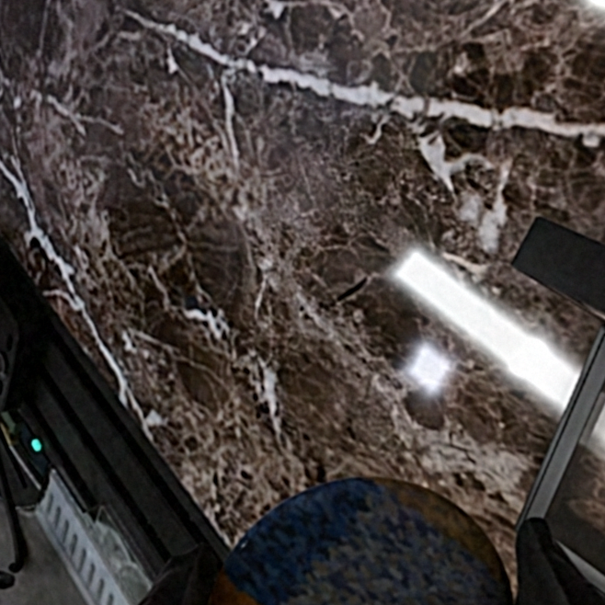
(1) Estimate depth: the spot at <591, 143>.
Solution: about 17.5 cm
(2) Estimate depth: the spot at <393, 145>.
Solution: about 22.4 cm
(3) Estimate depth: the spot at <204, 14>.
Solution: about 28.8 cm
(4) Estimate depth: the spot at <535, 384>.
Solution: about 19.8 cm
(5) Estimate depth: the spot at <176, 353>.
Solution: about 33.2 cm
(6) Estimate depth: the spot at <84, 450>.
Solution: about 41.0 cm
